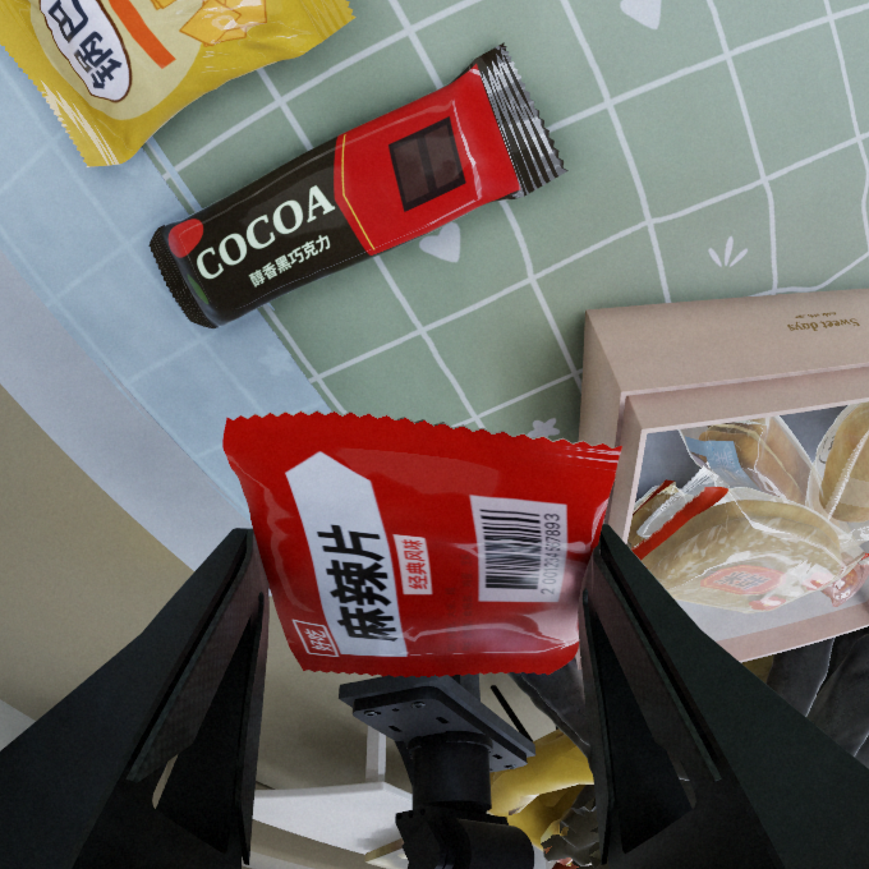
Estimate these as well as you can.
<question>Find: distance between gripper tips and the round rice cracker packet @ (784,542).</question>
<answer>6.2 in</answer>
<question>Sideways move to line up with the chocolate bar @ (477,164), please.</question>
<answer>0.6 in to the right</answer>
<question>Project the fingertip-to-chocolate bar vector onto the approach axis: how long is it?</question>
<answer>4.5 in</answer>
